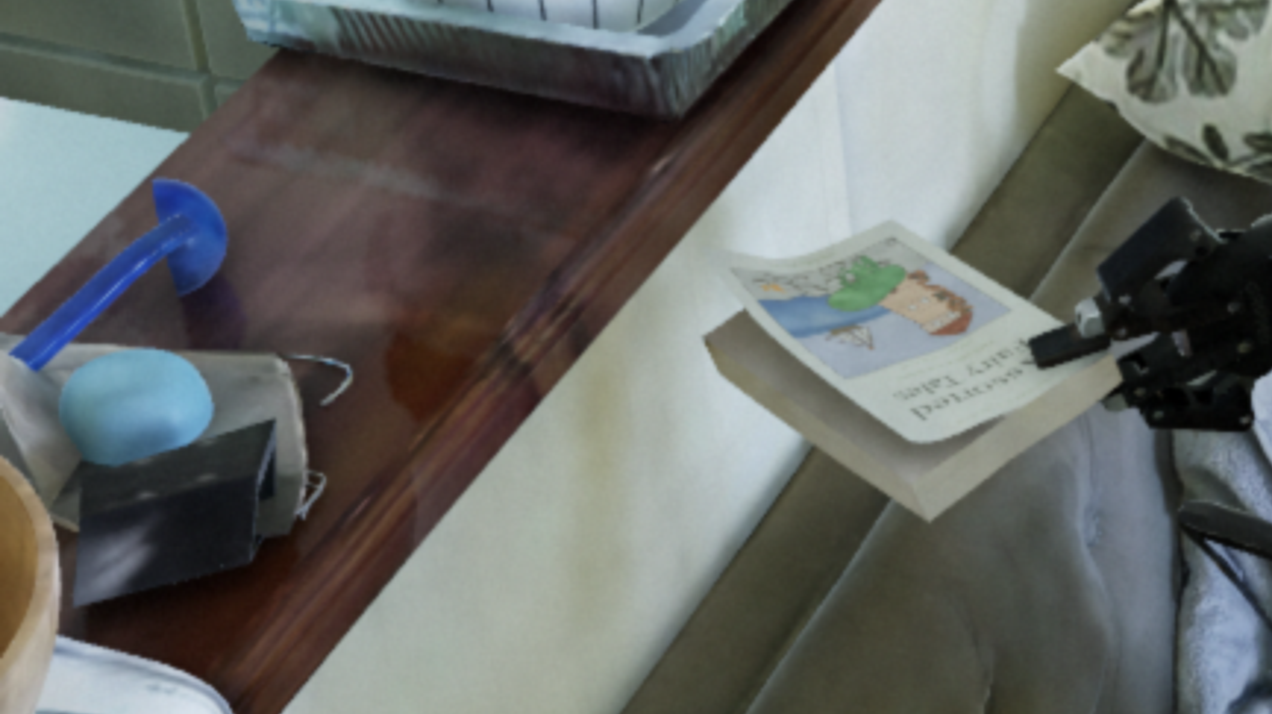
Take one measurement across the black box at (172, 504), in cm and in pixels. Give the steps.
Actual size ~ 5.9 cm
Edges: (157, 452), (193, 578)
Apparent size = sqrt((193 - 157)**2 + (578 - 452)**2) = 131 px
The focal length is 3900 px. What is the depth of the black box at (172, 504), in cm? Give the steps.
Depth = focal length * actual size / apparent size = 3900 * 5.9 / 131 = 175.6 cm
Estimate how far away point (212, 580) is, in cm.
173.3
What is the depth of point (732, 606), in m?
2.28
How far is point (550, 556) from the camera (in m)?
2.10
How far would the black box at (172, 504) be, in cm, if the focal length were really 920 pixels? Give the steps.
Depth = focal length * actual size / apparent size = 920 * 5.9 / 131 = 41.4 cm
